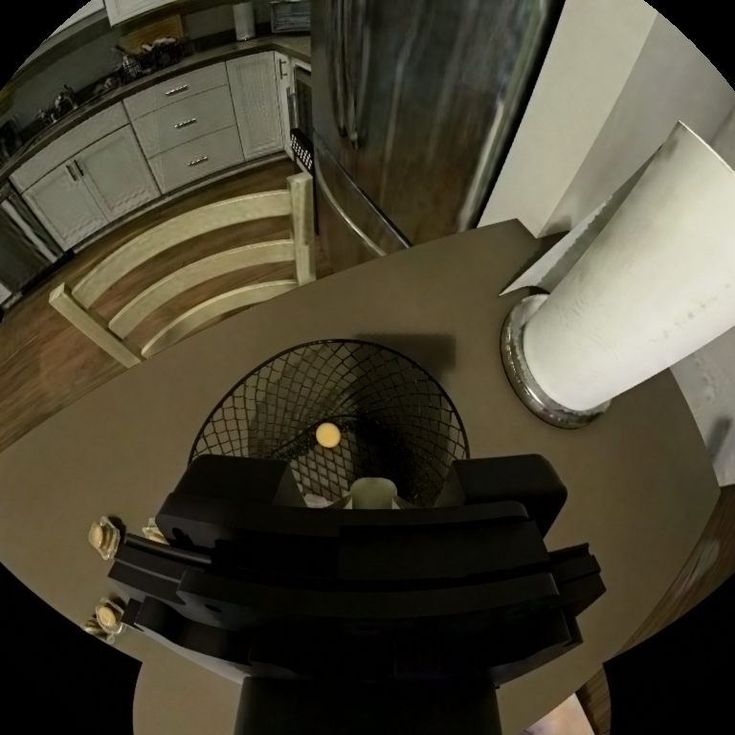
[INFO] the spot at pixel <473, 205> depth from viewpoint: 51.7 cm
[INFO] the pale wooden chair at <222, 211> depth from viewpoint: 42.0 cm
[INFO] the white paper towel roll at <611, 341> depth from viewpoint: 20.4 cm
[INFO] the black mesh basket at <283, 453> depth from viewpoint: 29.1 cm
